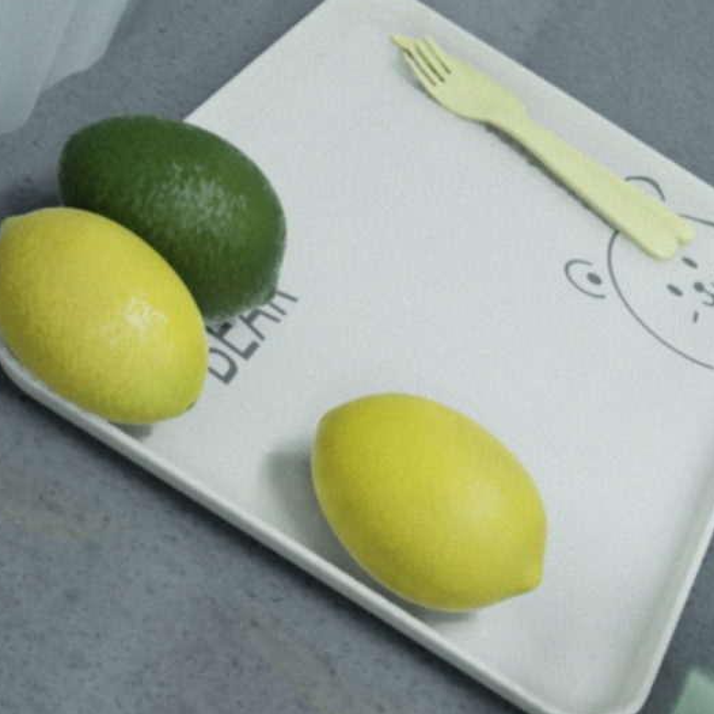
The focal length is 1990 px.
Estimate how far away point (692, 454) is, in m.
0.809
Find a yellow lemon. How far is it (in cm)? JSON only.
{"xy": [429, 504], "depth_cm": 63.4}
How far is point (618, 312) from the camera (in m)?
0.857
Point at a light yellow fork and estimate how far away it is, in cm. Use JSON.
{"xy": [452, 94], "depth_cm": 91.5}
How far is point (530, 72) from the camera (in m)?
0.944
